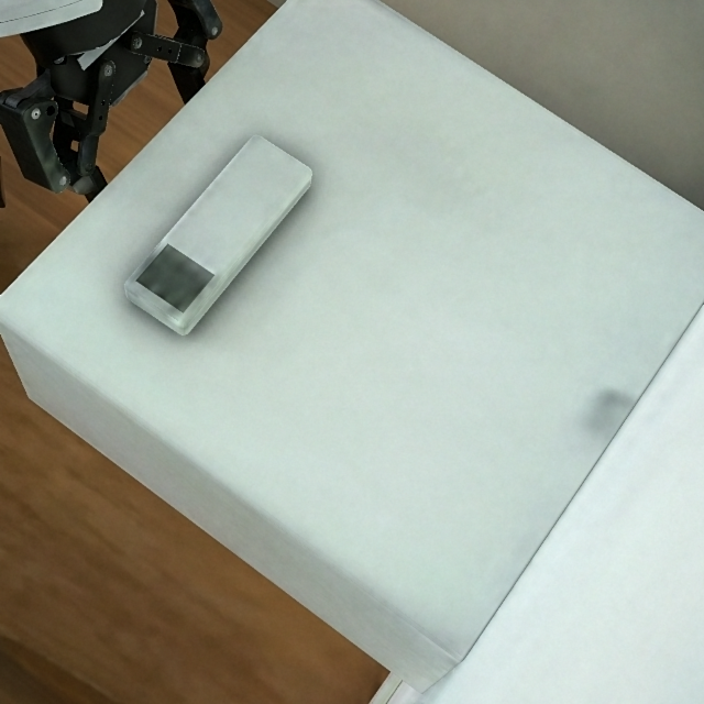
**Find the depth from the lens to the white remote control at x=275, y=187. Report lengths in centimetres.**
67.1 cm.

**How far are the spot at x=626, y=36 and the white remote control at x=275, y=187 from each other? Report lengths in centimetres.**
65.5 cm.

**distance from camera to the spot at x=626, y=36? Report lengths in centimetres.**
119.9 cm.

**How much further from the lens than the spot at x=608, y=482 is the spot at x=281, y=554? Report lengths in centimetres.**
16.4 cm.

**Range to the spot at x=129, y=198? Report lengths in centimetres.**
68.0 cm.

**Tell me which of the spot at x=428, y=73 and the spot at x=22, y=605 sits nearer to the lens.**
The spot at x=428, y=73.

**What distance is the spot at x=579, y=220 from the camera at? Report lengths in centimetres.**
70.2 cm.

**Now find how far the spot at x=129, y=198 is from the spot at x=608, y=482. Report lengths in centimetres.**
32.4 cm.

